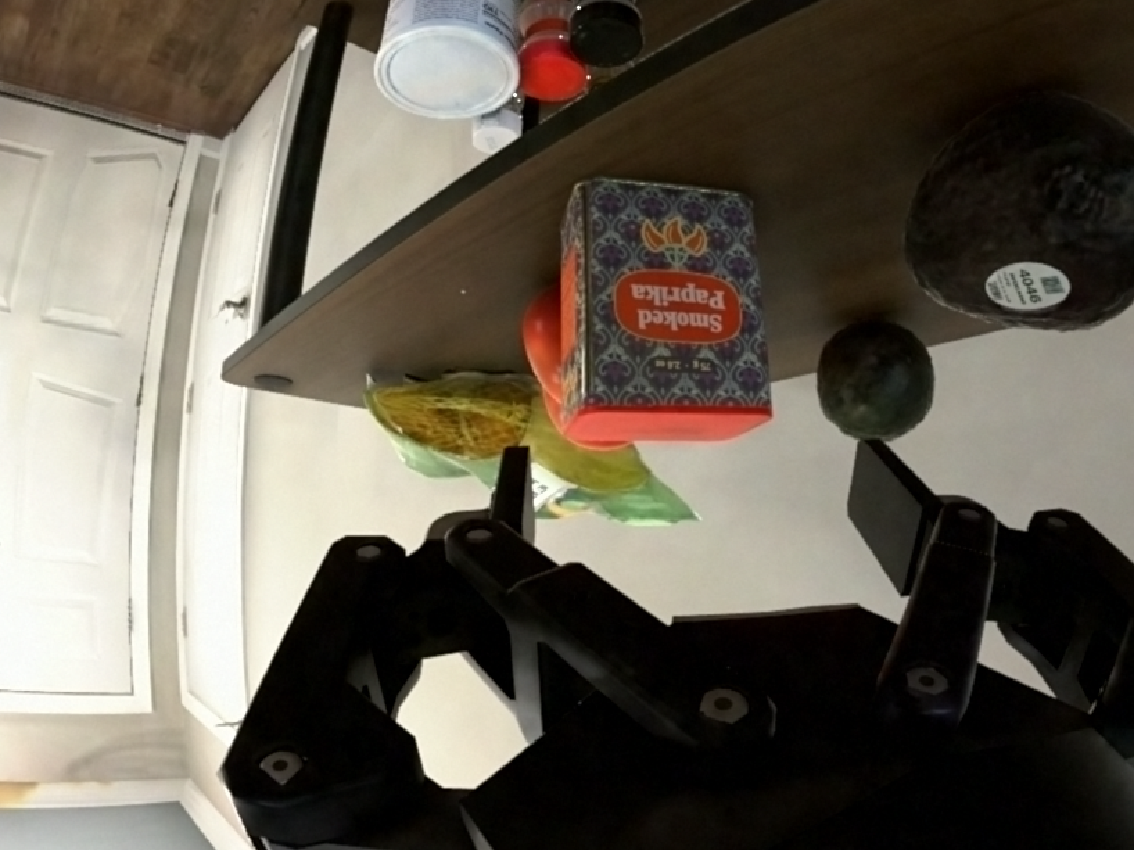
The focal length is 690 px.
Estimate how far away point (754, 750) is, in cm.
6.5
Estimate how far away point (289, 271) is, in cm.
45.0
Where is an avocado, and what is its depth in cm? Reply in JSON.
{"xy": [1055, 241], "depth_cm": 13.4}
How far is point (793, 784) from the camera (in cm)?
6.5
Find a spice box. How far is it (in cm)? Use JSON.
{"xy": [628, 282], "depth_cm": 20.8}
